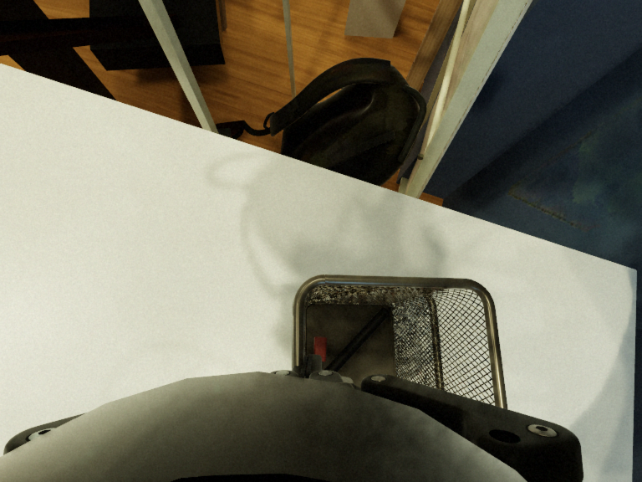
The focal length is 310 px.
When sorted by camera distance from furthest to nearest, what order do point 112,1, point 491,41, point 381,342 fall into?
point 112,1, point 491,41, point 381,342

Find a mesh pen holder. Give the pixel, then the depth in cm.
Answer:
(343, 315), 24.7 cm

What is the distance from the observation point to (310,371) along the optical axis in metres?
0.123

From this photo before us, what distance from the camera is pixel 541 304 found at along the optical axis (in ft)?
1.067

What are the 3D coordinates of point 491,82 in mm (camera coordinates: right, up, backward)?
(348, 323, -630)

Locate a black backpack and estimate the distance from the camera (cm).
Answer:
(353, 117), 75.6 cm

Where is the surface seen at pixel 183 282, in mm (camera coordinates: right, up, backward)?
(-133, -40, -299)

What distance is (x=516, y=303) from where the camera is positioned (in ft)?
1.060

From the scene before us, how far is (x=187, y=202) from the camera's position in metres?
0.318

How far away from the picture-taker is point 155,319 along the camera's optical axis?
289 mm

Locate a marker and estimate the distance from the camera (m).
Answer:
(374, 325), 0.239 m

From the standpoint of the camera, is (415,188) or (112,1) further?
(112,1)

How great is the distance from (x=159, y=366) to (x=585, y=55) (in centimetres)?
77.7

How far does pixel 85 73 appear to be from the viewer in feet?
2.287

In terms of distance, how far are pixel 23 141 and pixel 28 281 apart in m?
0.146

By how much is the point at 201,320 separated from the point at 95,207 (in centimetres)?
15.6

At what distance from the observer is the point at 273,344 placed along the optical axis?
293 mm

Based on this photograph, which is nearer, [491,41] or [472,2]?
[491,41]

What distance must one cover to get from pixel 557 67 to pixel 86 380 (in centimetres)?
82.4

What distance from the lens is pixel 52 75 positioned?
2.139ft
